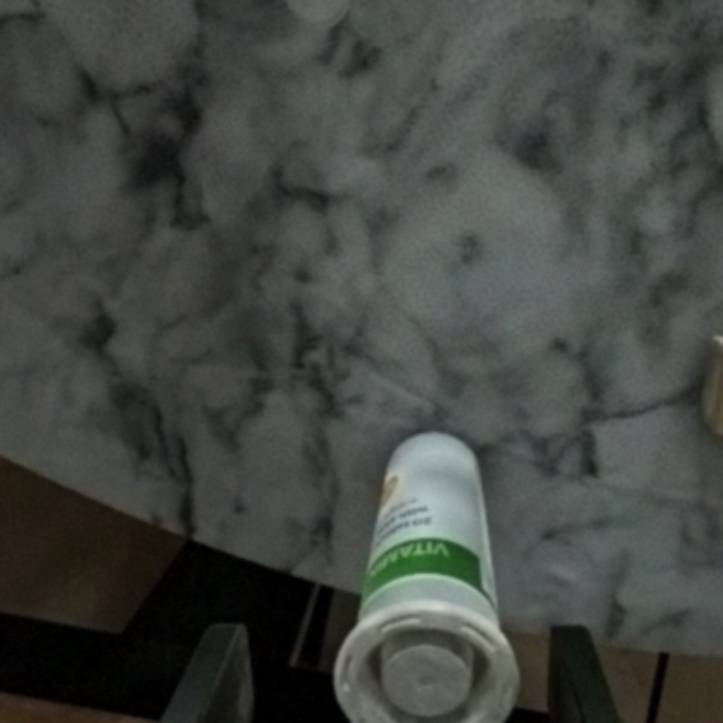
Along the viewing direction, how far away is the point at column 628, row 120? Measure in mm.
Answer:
I'd say 164 millimeters.
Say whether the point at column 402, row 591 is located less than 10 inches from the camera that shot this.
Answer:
yes
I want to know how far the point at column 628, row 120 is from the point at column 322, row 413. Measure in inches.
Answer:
The distance is about 4.6 inches.
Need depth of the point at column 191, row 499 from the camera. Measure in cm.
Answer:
The point at column 191, row 499 sits about 21.2 centimeters away.
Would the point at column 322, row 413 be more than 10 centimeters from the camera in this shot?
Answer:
yes
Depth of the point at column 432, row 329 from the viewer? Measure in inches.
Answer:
Depth: 7.3 inches.
